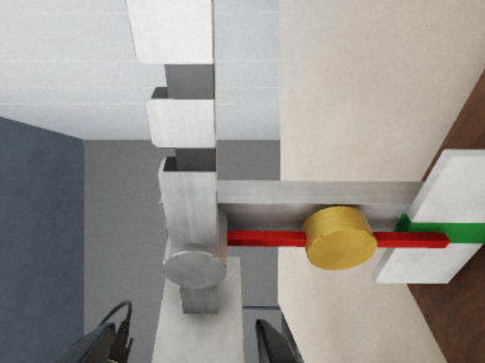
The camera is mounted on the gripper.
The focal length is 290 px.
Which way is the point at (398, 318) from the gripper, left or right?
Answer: Right
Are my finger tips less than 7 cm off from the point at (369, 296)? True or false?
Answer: False
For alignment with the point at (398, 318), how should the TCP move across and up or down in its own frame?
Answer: 12.3 cm to the right and 4.6 cm down
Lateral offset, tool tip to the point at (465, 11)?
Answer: 12.3 cm to the right
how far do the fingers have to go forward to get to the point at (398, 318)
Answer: 4.6 cm
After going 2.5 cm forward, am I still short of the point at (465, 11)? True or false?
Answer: True
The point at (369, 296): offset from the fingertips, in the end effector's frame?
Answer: 12.3 cm to the right, 6.0 cm down and 7.9 cm forward
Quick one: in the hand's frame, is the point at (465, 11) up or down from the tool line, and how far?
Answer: 12.0 cm up
